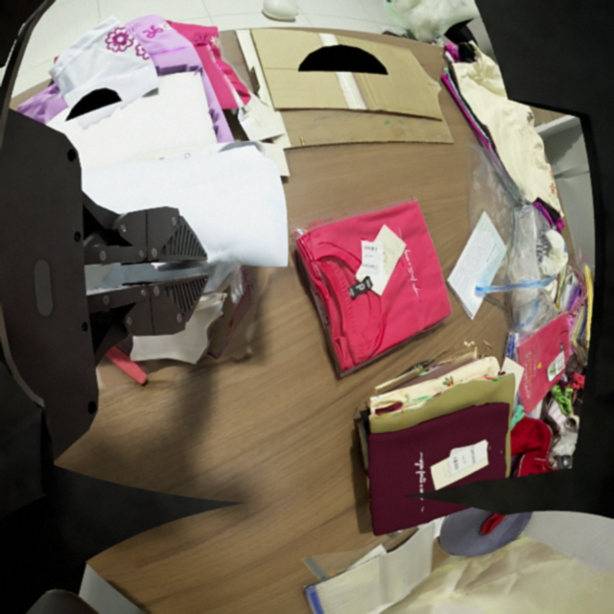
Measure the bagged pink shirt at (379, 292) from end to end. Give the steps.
Physical size ~ 19.7 cm
Edge pixels: (351, 213), (399, 345)
Size in pixels = sqrt((399 - 351)**2 + (345 - 213)**2) = 140 px
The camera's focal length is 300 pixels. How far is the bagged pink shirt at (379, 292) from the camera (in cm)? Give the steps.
Distance from the camera = focal length * physical size / size in pixels = 300 * 19.7 / 140 = 42.2 cm
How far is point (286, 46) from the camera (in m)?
0.375
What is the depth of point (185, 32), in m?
0.272
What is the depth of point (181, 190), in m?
0.221
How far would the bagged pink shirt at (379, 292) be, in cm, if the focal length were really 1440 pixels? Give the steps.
Distance from the camera = focal length * physical size / size in pixels = 1440 * 19.7 / 140 = 202.6 cm
